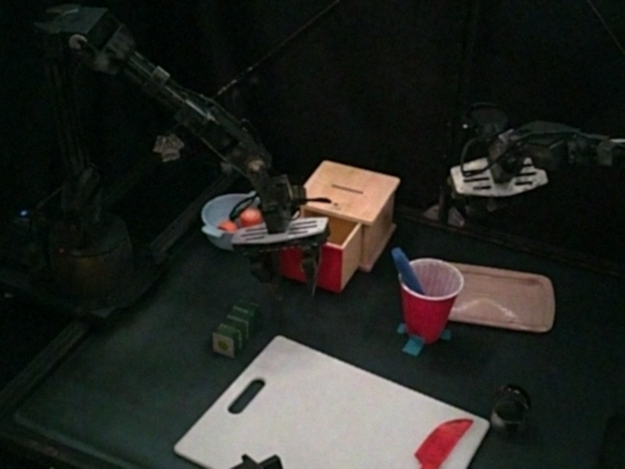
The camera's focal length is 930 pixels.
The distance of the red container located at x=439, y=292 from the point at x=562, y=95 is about 0.38 m.
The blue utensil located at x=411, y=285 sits 1.43 m from the camera.
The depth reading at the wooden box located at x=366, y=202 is 1.60 m.
